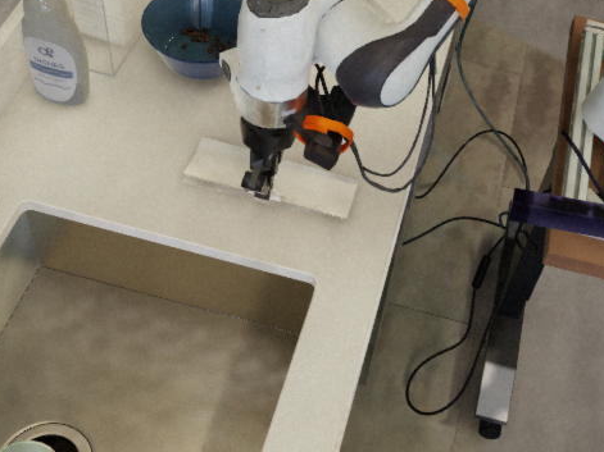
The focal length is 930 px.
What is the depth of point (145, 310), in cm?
135.0
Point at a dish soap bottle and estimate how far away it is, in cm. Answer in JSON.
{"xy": [48, 21], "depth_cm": 122.3}
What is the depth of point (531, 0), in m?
3.048
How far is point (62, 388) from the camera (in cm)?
125.9
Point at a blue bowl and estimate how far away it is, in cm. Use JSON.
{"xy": [158, 18], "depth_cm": 143.5}
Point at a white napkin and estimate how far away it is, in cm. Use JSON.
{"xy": [303, 183], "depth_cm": 132.2}
